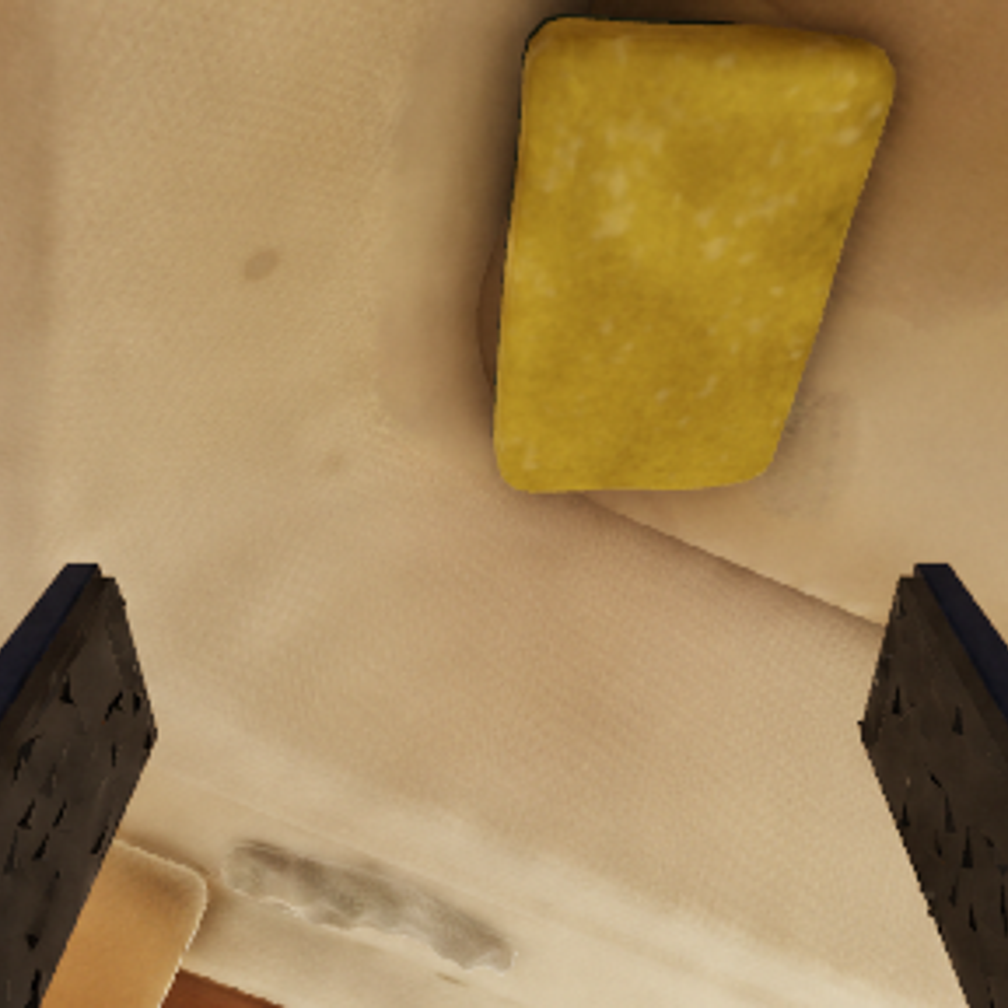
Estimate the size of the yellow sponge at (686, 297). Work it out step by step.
Actual size ≈ 11.5 cm
Endpoints: (669, 489), (713, 21)
Apparent size = √((713 - 669)² + (489 - 21)²) = 470 px
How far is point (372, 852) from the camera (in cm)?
26.8
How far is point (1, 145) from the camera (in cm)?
14.4
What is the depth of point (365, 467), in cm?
27.1
